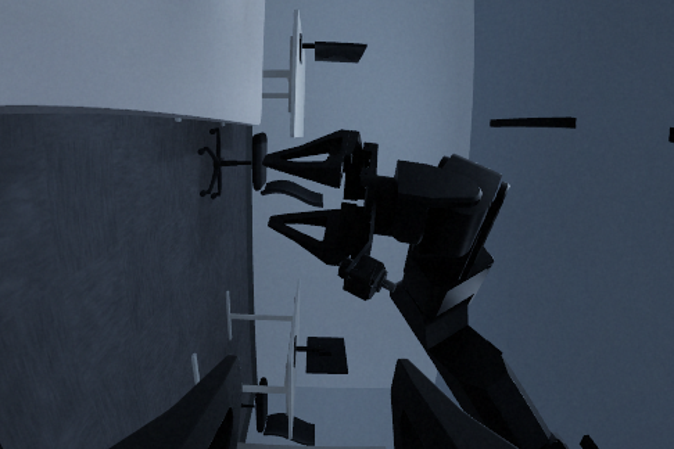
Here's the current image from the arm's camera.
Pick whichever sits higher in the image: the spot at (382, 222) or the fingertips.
The spot at (382, 222).
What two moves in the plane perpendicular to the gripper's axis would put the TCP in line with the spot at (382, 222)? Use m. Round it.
Right: 0.06 m, down: 0.06 m.
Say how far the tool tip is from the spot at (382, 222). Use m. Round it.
0.25 m.
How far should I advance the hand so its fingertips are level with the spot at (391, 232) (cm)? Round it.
24 cm.
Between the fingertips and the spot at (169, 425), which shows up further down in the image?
The spot at (169, 425).
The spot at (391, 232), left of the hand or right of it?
Right.
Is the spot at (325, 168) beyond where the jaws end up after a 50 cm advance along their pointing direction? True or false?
False.
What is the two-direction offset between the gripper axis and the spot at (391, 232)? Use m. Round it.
Right: 0.07 m, down: 0.06 m.
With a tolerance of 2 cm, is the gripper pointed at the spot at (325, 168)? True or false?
True.
